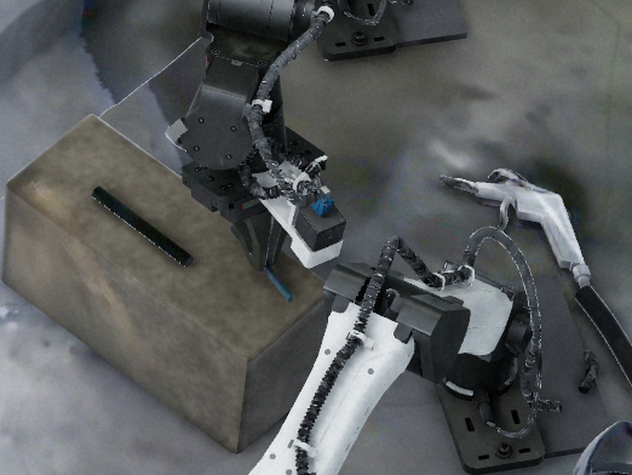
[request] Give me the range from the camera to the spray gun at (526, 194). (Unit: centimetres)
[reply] 416
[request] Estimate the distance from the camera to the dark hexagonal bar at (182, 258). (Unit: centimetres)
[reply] 393
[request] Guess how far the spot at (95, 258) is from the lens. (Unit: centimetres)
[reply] 394
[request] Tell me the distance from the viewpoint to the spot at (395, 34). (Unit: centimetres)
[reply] 426
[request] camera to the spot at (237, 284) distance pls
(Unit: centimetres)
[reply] 393
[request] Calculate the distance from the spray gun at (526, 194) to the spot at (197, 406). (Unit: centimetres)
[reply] 38
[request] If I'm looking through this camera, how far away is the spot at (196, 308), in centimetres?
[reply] 391
